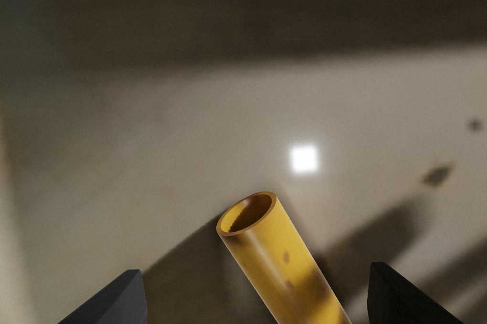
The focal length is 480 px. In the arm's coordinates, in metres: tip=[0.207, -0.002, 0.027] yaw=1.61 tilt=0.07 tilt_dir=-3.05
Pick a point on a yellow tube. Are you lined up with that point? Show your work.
Yellow tube: at (259, 253)
Going straight down, the gripper lands at: (257, 244)
Gap right in the image: about 0.001 m
Gap up in the image: about -0.003 m
Image right, in the arm's axes = (cos(yaw), sin(yaw)) = (cos(1.61), sin(1.61)) = (-0.039, 0.999)
Image up, in the arm's axes = (-sin(yaw), cos(yaw)) = (-0.999, -0.039)
Move = gap right * image right + gap up * image up = 0.001 * (-0.039, 0.999) + (-0.003) * (-0.999, -0.039) = (0.003, 0.001) m
New position = tip + move = (0.207, -0.002) + (0.003, 0.001) = (0.210, -0.001) m
Length of the move = sqrt(0.003^2 + 0.001^2) = 0.003 m
Lined up (within 0.02 m)? 0.003 < 0.02, so yes
